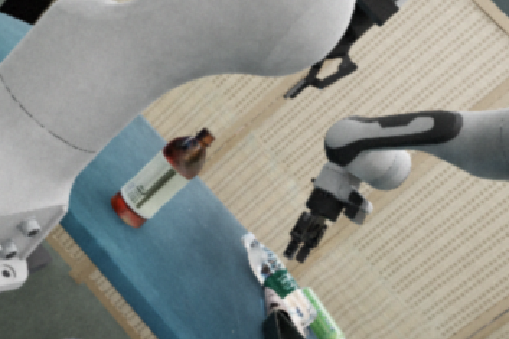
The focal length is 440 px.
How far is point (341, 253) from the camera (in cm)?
152.3
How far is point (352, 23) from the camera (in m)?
0.599
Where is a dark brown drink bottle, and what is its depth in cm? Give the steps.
Pixel: (182, 157)
Endpoints: (121, 218), (210, 132)
Apparent size = √((210 - 121)² + (218 - 132)²) = 124 px
Actual size ≈ 19.0 cm
Depth = focal length · actual size / apparent size = 440 · 19.0 / 124 = 67.4 cm
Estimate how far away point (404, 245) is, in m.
1.470
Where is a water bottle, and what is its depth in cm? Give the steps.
Pixel: (267, 269)
Endpoints: (248, 241), (309, 324)
Apparent size = √((309 - 248)² + (324 - 241)²) = 103 px
Actual size ≈ 21.6 cm
Depth = focal length · actual size / apparent size = 440 · 21.6 / 103 = 92.3 cm
